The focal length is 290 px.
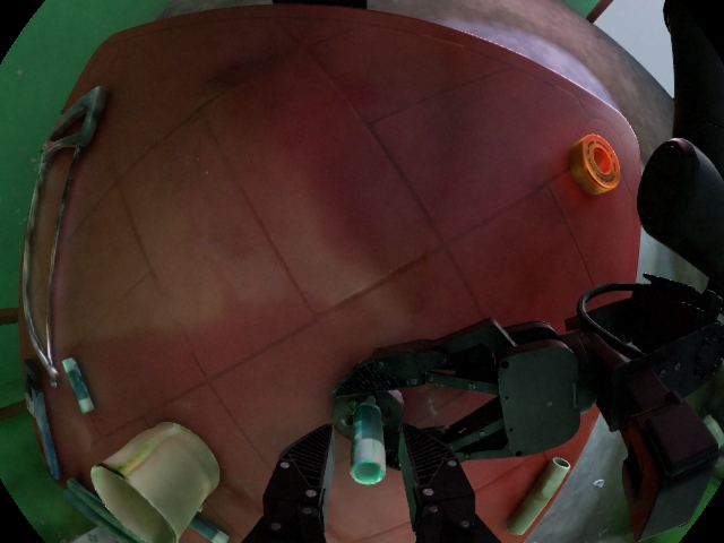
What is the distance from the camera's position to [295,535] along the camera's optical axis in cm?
7.4

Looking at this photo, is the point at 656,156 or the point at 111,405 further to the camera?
the point at 111,405

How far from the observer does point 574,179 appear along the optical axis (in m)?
0.222

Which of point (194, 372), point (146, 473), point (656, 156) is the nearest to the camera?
point (656, 156)

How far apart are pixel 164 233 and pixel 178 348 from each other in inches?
4.33

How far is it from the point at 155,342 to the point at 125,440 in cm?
16.9

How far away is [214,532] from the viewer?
21.3 centimetres

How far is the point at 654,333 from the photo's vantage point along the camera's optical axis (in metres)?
0.113

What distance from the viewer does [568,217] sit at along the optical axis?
22.2 centimetres

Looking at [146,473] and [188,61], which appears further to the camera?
[188,61]

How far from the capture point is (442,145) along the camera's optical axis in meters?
0.224

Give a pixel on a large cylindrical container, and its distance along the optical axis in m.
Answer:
[186,471], 0.181 m

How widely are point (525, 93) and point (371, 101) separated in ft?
0.537

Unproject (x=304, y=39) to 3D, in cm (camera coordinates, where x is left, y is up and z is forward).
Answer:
(5.9, 24.2, 22.7)

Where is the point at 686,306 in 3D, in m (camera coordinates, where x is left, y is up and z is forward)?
(-0.189, -0.020, 0.089)

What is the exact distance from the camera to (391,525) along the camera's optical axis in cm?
22.3

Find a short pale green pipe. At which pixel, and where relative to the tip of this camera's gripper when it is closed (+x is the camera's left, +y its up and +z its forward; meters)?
(552, 473), offset (-0.204, -0.107, 0.042)

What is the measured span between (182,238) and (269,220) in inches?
3.50

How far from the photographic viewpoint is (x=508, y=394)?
0.453 feet

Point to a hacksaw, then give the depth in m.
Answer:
(98, 94), 0.211 m
